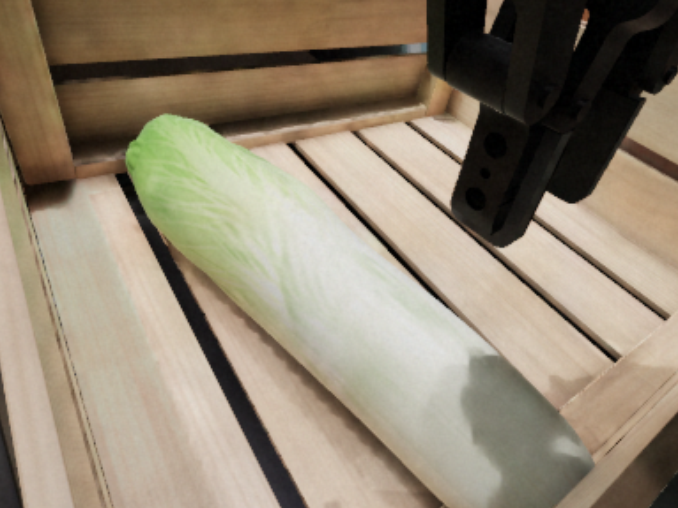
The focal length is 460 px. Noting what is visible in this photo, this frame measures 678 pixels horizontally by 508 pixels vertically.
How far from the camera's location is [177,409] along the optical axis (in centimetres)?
23.2

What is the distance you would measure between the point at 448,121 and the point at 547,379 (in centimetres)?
33.0

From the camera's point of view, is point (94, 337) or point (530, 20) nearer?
point (530, 20)

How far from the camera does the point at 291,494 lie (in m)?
0.24

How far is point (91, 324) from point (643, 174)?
0.42 metres

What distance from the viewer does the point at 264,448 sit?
0.832ft

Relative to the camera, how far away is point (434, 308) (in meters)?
0.20

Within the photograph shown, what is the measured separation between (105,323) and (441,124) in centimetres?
39.4

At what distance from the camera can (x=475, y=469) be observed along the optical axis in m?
0.17

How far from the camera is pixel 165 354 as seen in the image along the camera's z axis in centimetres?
25.2

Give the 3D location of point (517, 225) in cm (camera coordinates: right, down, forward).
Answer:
(4.7, -0.8, 12.0)

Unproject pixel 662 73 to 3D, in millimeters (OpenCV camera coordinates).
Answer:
(87, -49, 119)

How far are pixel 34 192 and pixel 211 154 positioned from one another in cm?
15.4

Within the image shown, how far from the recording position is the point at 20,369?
90 mm

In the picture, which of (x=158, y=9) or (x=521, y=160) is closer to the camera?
(x=521, y=160)

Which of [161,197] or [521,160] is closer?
[521,160]

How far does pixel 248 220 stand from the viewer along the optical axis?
0.763ft
